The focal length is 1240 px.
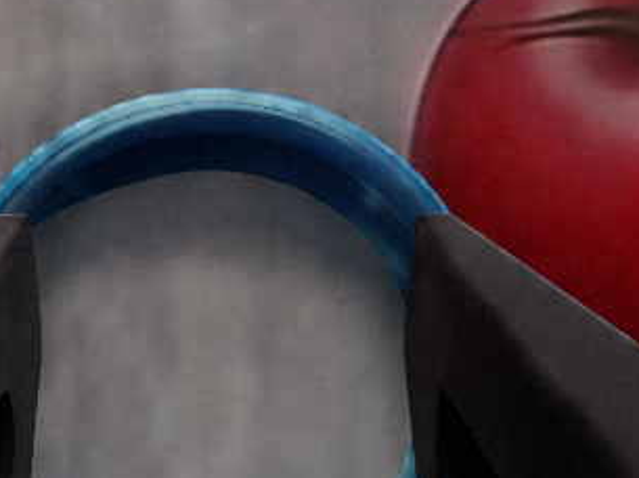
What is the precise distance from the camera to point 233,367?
0.131 meters

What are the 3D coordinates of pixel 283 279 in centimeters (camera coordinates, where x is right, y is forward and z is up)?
(-0.4, 13.3, -0.4)

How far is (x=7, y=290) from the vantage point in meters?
0.087

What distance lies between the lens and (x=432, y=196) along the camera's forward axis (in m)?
0.126

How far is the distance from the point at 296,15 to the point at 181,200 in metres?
0.025

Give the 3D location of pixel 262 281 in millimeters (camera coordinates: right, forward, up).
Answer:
(-6, 133, -5)

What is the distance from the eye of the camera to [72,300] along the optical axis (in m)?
0.130

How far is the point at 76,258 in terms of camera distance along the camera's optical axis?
0.431 feet

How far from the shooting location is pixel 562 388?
64mm

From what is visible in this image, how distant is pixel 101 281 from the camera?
13.1 centimetres

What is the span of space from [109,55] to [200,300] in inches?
1.17

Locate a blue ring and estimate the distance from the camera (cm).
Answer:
(109,149), 13.2 cm

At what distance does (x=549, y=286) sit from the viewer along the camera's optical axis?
8.1 centimetres

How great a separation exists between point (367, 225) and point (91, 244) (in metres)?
0.030

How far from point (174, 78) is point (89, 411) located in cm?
3.8
